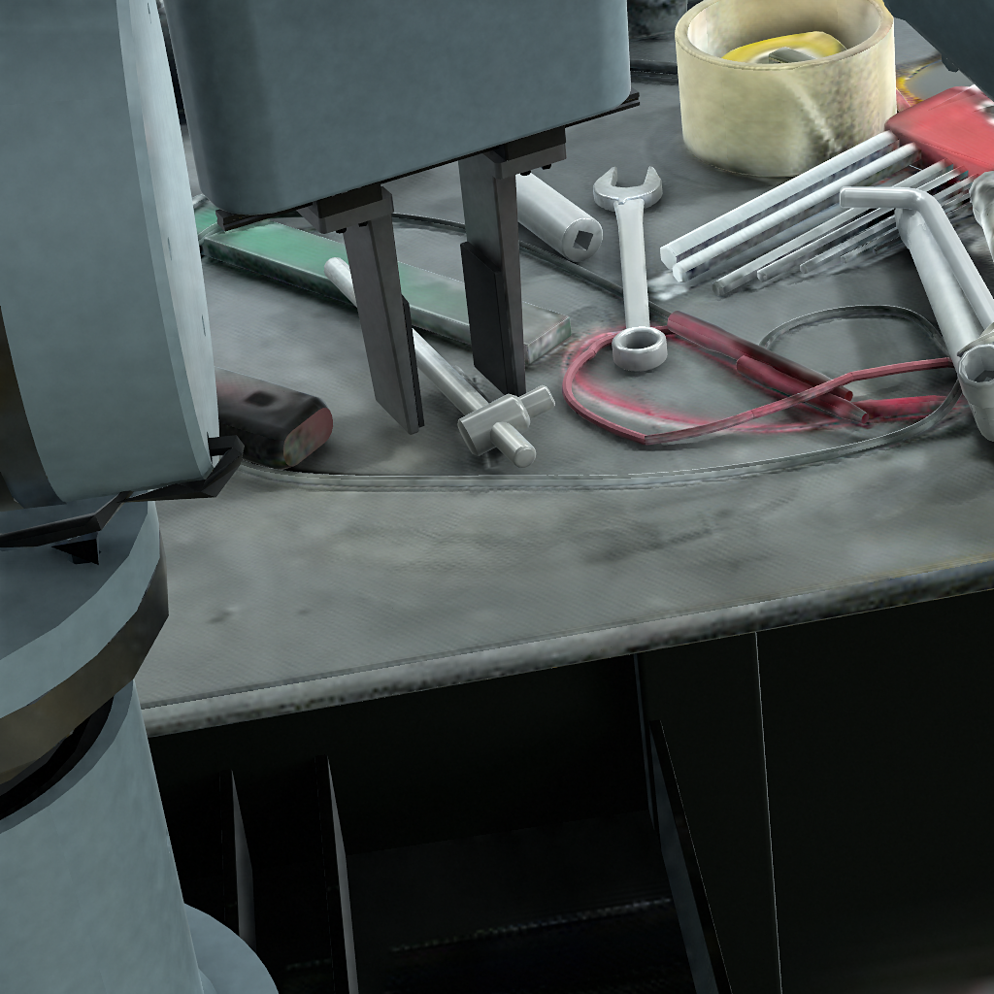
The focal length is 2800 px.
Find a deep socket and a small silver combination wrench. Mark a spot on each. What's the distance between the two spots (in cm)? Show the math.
Deep socket: pixel (571, 243), depth ≈ 109.9 cm
Small silver combination wrench: pixel (634, 274), depth ≈ 108.0 cm
Offset across the image ≈ 2.7 cm
Depth offset = 109.9 - 108.0 = 1.9 cm
Total distance = √(offset across the image² + depth offset²) = √(2.7² + 1.9²) = 3.3 cm
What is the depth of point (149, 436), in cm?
49.7
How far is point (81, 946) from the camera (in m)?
0.57
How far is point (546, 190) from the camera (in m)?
1.12
